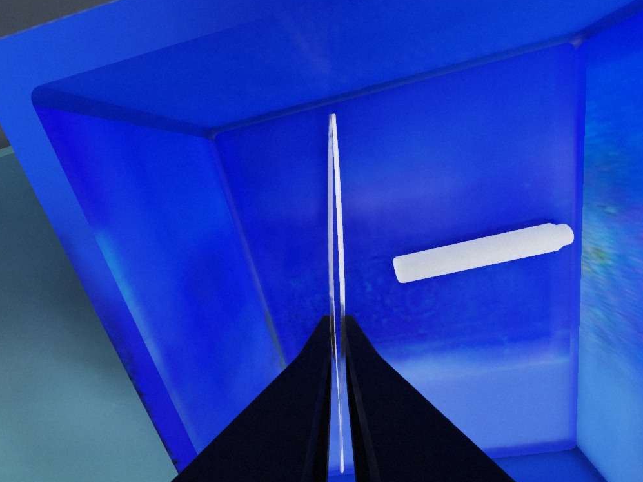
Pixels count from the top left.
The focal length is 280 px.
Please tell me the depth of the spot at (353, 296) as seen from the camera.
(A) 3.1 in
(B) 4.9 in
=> (B)
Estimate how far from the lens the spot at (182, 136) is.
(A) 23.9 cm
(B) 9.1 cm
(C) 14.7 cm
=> (B)
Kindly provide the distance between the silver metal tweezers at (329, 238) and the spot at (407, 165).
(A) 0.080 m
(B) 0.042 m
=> (B)
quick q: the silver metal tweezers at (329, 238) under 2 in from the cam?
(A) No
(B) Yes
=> (A)
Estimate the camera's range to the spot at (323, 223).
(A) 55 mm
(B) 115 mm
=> (B)
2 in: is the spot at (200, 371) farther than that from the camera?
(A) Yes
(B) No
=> (A)
